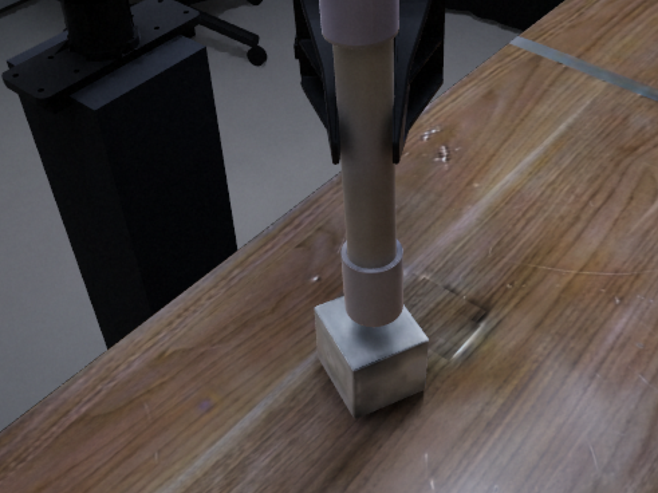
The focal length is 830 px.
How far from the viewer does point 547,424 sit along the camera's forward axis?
19.65 inches

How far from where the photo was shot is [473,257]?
602mm

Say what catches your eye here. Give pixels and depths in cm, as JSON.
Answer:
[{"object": "white pipe", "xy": [361, 79], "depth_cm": 36.0}, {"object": "white cube", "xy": [367, 378], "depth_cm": 48.2}]

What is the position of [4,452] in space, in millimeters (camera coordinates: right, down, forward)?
(-194, 123, 499)

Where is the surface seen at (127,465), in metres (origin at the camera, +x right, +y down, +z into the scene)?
(-0.118, 0.129, 0.489)

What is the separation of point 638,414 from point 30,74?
1.991 ft

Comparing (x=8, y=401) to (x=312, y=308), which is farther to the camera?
(x=8, y=401)

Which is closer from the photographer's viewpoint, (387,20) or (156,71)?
(387,20)

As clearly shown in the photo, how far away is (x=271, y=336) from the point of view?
55.5 cm

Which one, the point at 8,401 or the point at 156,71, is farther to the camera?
the point at 8,401

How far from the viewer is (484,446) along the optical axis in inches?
19.28

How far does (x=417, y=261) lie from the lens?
601mm

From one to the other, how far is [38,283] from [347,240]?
59.88 inches

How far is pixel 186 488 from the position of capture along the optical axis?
0.477 metres

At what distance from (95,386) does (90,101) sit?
33.3 cm

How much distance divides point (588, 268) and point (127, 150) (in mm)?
455

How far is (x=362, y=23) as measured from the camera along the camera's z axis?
0.338 meters

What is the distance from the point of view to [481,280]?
1.920ft
